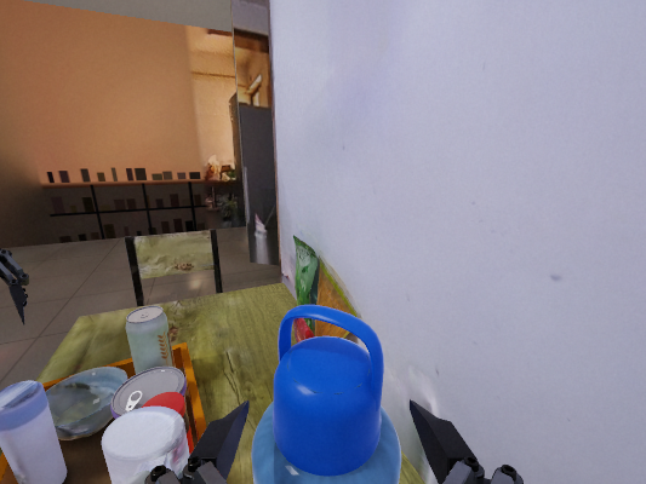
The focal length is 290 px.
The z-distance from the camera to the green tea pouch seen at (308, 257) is 0.685 m.
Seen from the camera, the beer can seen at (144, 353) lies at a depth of 0.494 m.
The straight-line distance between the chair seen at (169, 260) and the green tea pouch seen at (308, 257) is 0.818 m.
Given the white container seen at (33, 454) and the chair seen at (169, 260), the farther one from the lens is the chair.
